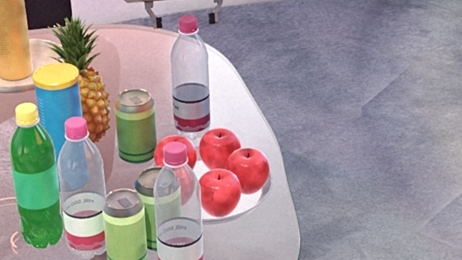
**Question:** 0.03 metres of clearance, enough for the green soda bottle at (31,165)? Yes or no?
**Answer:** no

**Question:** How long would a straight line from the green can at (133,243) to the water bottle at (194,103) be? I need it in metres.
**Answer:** roughly 0.36 metres

